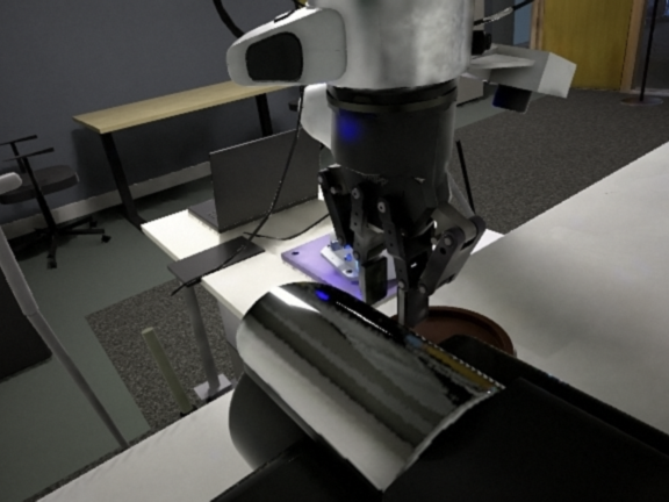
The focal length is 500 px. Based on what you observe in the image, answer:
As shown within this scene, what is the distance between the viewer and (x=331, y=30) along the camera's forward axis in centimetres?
24.1

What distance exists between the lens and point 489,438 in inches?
5.07

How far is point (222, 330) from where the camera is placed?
222.1 cm

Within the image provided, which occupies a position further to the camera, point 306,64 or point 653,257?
point 653,257

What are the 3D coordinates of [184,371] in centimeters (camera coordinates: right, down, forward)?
(-60.1, 48.1, 200.0)

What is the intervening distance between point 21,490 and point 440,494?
6.250ft

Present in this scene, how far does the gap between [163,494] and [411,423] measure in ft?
1.232

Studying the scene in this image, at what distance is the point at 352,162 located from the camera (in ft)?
0.947

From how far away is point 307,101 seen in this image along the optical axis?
0.878 metres

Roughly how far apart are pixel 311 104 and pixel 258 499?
31.66 inches

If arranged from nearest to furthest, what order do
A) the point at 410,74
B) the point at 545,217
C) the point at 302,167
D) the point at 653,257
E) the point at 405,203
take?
the point at 410,74
the point at 405,203
the point at 653,257
the point at 545,217
the point at 302,167

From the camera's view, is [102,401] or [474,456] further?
[102,401]

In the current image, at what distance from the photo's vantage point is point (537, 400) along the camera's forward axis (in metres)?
0.137

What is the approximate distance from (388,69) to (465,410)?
170mm

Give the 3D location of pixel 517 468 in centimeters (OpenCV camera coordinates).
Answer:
(4.4, 5.2, 12.0)

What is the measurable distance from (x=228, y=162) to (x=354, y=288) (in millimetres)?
491

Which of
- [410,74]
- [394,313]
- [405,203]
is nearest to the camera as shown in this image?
[410,74]

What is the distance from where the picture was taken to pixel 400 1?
0.743 ft

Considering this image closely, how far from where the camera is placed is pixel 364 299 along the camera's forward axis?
15.17 inches

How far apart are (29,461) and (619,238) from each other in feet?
6.123

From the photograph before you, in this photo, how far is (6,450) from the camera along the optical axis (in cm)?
173.4

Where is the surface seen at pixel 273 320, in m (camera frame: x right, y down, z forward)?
(-0.022, 0.025, 0.178)

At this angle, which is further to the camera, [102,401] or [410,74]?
[102,401]
